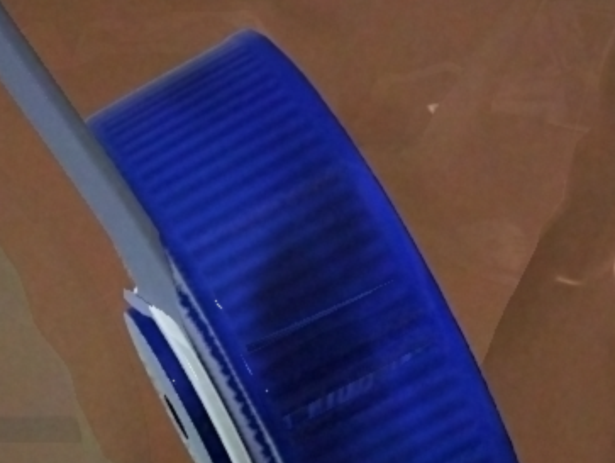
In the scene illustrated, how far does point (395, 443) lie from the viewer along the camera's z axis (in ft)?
0.90

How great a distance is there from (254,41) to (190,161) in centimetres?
2.0

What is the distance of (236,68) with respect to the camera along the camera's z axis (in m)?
0.29

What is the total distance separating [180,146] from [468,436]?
0.04 metres

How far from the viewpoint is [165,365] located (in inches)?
11.49

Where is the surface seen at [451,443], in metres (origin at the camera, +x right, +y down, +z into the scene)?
(0.014, 0.021, 0.276)

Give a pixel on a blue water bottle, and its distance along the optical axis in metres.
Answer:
(273,199), 0.276 metres

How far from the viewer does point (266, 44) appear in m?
0.29

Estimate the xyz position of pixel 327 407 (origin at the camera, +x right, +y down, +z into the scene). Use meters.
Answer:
(0.002, 0.017, 0.272)

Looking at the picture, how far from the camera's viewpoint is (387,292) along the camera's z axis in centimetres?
27.3

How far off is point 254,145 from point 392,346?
0.03m

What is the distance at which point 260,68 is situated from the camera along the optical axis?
0.29 m

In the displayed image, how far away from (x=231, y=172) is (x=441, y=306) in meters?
0.03

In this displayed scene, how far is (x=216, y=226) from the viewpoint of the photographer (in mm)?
275

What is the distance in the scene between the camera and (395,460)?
274mm
